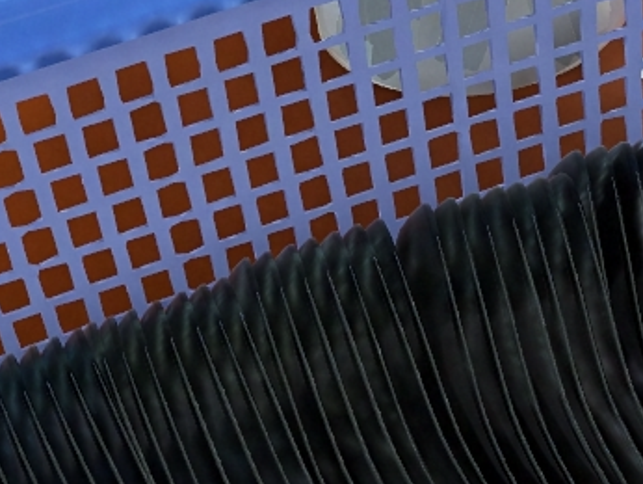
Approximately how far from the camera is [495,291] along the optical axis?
344 millimetres

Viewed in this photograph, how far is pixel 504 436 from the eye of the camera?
1.082 ft

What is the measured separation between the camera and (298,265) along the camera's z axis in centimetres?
35.5

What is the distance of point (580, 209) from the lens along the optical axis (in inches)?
14.03

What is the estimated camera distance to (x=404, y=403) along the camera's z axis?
1.095ft

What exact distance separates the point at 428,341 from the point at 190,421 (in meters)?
0.065

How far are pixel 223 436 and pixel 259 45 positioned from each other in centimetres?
11.2

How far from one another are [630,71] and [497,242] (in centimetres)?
8.7

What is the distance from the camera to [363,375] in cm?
33.2

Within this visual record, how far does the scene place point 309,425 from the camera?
0.330 meters

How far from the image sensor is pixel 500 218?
360 mm

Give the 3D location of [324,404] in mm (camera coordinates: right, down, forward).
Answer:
(1, 42, 333)

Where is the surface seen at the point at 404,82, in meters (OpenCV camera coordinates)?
(0.024, -0.047, 0.386)

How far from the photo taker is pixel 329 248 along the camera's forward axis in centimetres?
36.3

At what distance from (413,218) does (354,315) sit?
0.141 ft

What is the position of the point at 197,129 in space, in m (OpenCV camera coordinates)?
(-0.035, -0.032, 0.371)
